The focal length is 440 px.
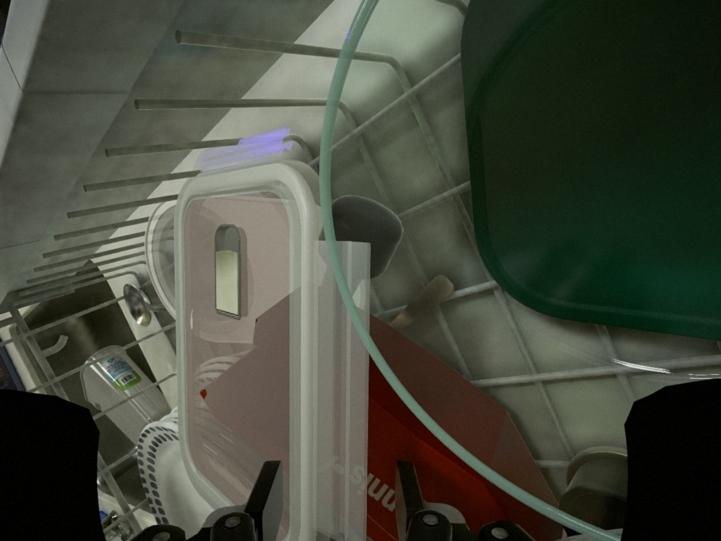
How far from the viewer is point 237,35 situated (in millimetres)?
156

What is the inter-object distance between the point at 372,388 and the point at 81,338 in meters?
1.143

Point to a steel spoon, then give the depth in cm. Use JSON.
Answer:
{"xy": [135, 300], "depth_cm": 43.6}

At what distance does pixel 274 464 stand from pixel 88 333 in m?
1.124

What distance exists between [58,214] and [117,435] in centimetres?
104.5

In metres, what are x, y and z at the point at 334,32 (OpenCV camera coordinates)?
(-0.012, -0.110, 0.205)

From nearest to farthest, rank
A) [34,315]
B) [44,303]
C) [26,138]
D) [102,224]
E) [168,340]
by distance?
[26,138] < [102,224] < [168,340] < [44,303] < [34,315]

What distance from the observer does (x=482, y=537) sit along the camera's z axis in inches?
4.76

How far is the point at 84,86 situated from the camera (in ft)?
0.397

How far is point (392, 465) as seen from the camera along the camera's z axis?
7.44 inches

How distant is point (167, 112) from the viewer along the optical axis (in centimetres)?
19.0

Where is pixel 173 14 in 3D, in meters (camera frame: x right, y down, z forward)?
(-0.046, -0.062, 0.108)

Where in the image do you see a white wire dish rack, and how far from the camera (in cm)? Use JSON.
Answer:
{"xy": [86, 94], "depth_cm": 12.4}

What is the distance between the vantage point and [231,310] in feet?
0.683

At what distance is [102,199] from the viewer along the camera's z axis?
0.854 ft

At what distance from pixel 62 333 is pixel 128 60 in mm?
1173

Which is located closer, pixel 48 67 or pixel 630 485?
pixel 630 485

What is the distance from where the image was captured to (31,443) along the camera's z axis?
1.5cm

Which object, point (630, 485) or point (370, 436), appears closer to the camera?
point (630, 485)
